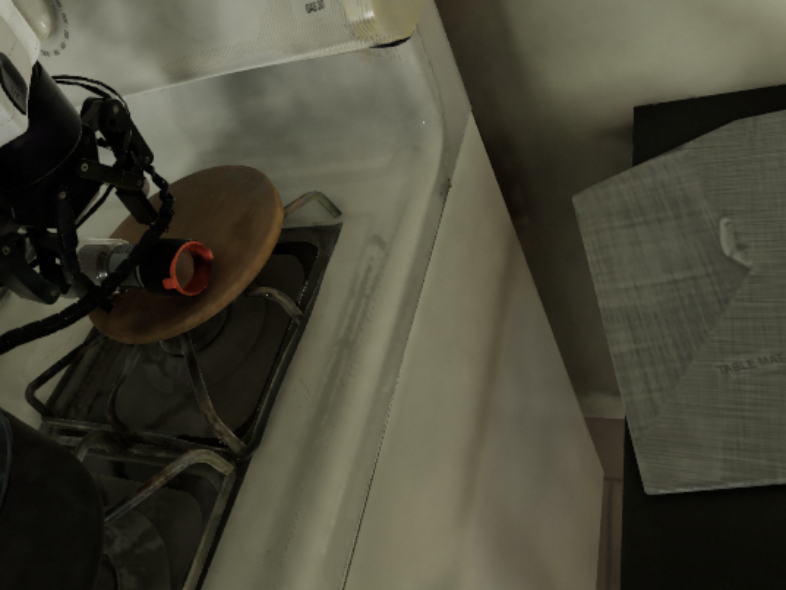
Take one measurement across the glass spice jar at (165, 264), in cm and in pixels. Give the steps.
Actual size ≈ 4.0 cm
Opposite edges: (165, 238), (165, 295)
Size in pixels = 295 - 238 = 57 px
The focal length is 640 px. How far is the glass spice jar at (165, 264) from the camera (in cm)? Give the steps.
Depth = focal length * actual size / size in pixels = 640 * 4.0 / 57 = 44.9 cm
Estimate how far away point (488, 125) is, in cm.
78.5
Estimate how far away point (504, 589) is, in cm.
61.8
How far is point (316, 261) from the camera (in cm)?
51.4
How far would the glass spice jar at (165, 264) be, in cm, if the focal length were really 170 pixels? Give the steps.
Depth = focal length * actual size / size in pixels = 170 * 4.0 / 57 = 11.9 cm
